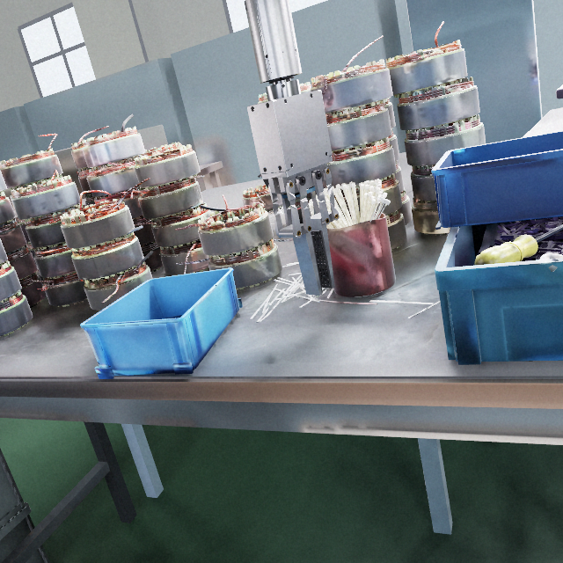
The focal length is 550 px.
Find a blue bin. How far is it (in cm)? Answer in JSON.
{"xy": [143, 339], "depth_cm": 65.3}
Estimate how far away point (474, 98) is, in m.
0.83
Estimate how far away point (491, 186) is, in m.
0.58
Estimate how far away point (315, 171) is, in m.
0.63
